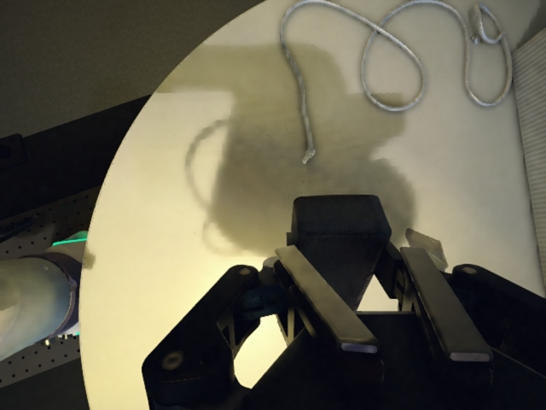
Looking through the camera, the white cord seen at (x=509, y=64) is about 36 cm away.
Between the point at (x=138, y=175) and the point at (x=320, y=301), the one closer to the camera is the point at (x=320, y=301).
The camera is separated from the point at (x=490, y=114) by 36 cm.
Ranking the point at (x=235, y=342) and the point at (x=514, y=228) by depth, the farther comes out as the point at (x=514, y=228).
